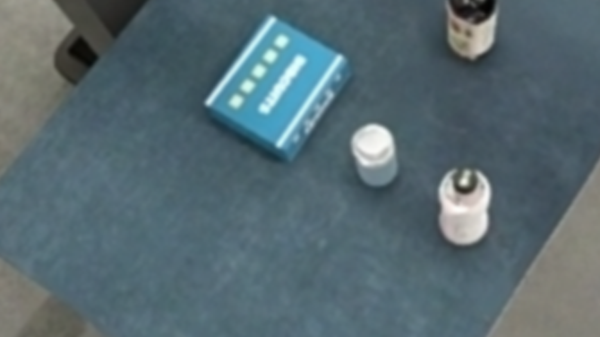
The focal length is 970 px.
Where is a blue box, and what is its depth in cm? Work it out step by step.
Position in the image: (256, 100)
Opposite edges: (245, 135), (311, 38)
Span in pixels = √((311 − 245)² + (135 − 38)²) = 117 px
Real span ≈ 16.9 cm
Distance = focal length × real span ÷ span in pixels = 970 × 16.9 ÷ 117 = 140.1 cm
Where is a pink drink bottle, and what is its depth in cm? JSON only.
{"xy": [469, 209], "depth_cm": 120.2}
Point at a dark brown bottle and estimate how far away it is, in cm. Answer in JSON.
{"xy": [476, 44], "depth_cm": 137.5}
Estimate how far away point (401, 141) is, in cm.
140.0
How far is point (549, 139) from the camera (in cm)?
139.2
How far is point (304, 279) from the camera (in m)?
1.355
